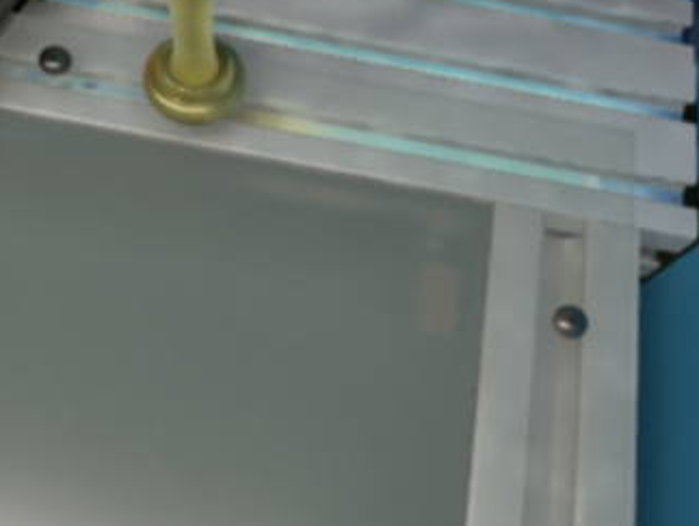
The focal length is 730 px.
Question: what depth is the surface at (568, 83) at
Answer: roughly 10 inches

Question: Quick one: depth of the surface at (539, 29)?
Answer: roughly 10 inches

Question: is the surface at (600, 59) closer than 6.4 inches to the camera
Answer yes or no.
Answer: no

